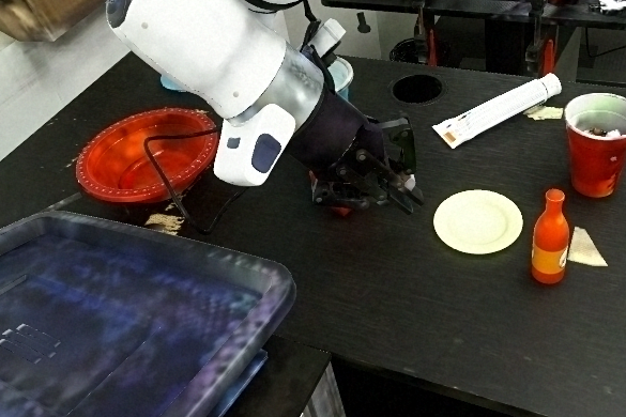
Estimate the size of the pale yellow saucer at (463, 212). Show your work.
True size ≈ 9.6 cm
Opposite edges: (433, 222), (522, 222)
Apparent size = 522 - 433 = 89 px
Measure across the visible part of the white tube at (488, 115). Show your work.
True size ≈ 15.3 cm
Opposite edges: (442, 137), (546, 89)
Apparent size = √((546 - 442)² + (137 - 89)²) = 115 px
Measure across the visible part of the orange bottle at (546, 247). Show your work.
True size ≈ 3.2 cm
Opposite edges: (533, 246), (567, 250)
Apparent size = √((567 - 533)² + (250 - 246)²) = 34 px
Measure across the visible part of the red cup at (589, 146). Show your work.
True size ≈ 11.1 cm
Opposite edges: (573, 185), (613, 94)
Apparent size = √((613 - 573)² + (185 - 94)²) = 99 px
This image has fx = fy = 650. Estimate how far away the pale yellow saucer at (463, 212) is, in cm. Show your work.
Distance from the camera = focal length · true size / apparent size = 650 · 9.6 / 89 = 70.1 cm
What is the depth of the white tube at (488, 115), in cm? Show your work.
Distance from the camera = focal length · true size / apparent size = 650 · 15.3 / 115 = 86.5 cm
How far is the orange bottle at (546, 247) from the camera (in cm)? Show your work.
Distance from the camera = focal length · true size / apparent size = 650 · 3.2 / 34 = 61.2 cm
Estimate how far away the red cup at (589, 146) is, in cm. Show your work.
Distance from the camera = focal length · true size / apparent size = 650 · 11.1 / 99 = 72.9 cm
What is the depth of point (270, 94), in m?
0.536
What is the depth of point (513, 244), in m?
0.698
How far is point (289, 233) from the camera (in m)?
0.748
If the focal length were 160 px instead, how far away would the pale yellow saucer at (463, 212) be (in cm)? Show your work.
Distance from the camera = focal length · true size / apparent size = 160 · 9.6 / 89 = 17.3 cm
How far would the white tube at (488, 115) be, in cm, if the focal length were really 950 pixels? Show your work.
Distance from the camera = focal length · true size / apparent size = 950 · 15.3 / 115 = 126.4 cm
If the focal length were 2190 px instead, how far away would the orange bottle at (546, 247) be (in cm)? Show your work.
Distance from the camera = focal length · true size / apparent size = 2190 · 3.2 / 34 = 206.1 cm
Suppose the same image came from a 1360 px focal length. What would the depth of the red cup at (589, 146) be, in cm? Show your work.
Distance from the camera = focal length · true size / apparent size = 1360 · 11.1 / 99 = 152.5 cm
